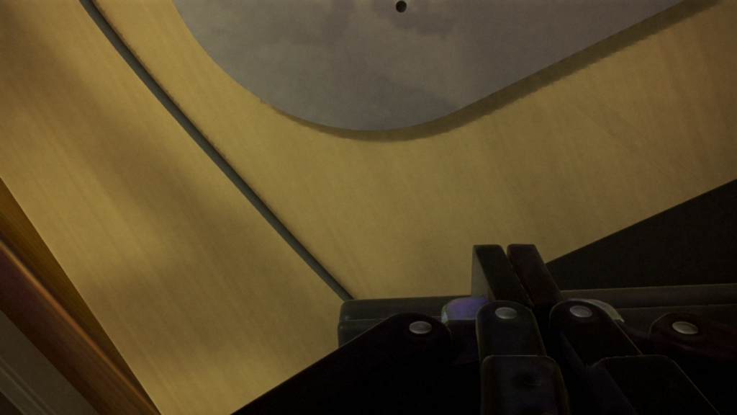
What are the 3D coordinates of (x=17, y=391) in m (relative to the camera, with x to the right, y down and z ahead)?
(-0.679, 0.356, 1.183)

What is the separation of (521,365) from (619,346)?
0.083 ft

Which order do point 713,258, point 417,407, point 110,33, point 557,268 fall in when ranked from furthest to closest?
point 557,268
point 110,33
point 713,258
point 417,407

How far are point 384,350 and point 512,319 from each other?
28 millimetres

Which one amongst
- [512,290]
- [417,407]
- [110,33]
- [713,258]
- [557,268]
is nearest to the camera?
[417,407]

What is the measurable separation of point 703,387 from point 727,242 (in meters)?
0.164

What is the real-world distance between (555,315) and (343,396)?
50 millimetres

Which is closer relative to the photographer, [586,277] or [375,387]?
[375,387]

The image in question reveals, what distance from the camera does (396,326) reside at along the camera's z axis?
120 millimetres

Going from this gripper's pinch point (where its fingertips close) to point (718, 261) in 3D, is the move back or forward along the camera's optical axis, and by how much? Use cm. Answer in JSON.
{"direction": "forward", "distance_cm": 7.5}

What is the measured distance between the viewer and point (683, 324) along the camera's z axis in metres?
0.118

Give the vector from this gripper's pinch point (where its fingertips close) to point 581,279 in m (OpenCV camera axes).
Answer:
(0.061, 0.014, 0.110)

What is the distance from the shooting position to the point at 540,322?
0.133 metres

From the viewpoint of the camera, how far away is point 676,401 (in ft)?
0.294

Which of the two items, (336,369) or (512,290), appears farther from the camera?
(512,290)

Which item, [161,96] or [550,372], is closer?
[550,372]

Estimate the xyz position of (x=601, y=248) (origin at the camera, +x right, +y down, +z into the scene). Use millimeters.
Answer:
(114, 20, 299)

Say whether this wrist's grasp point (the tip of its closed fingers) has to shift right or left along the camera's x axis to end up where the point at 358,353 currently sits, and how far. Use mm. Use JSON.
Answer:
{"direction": "left", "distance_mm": 39}

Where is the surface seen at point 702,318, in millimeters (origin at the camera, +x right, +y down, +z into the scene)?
(66, 22, 121)

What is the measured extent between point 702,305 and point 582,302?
0.350 ft

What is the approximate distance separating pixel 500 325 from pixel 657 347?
0.098ft

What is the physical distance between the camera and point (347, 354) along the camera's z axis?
0.363ft

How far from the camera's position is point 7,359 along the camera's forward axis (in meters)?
1.199

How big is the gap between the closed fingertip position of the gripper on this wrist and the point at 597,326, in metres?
0.052

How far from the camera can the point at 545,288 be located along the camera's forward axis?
0.140 m

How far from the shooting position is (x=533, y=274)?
0.147m

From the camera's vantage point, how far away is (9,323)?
1255 millimetres
